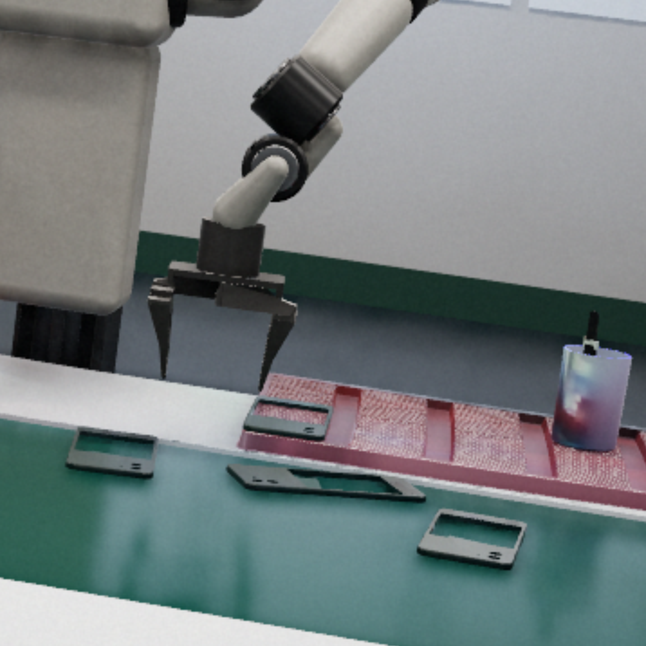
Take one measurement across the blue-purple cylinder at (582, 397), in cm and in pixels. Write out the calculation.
Real size ≈ 6.2 cm
Opposite edges: (557, 394), (624, 403)
Size in the image = √((624 - 557)² + (403 - 394)²) = 68 px
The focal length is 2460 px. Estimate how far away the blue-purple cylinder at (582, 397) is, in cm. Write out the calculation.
Depth = focal length × real size / size in the image = 2460 × 6.2 / 68 = 224.3 cm
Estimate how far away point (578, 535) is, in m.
2.054
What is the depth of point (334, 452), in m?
2.199
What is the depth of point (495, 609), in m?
1.782
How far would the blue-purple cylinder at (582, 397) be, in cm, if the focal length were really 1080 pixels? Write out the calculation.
Depth = focal length × real size / size in the image = 1080 × 6.2 / 68 = 98.5 cm
